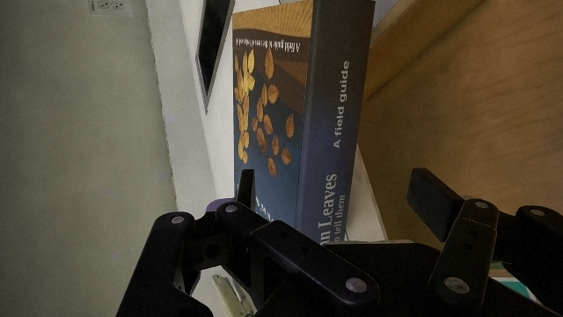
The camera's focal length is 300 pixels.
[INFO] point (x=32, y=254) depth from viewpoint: 0.65 m
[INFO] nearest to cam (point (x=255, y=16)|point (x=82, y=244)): point (x=255, y=16)
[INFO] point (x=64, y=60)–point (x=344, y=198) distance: 0.91 m
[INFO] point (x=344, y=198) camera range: 0.24 m
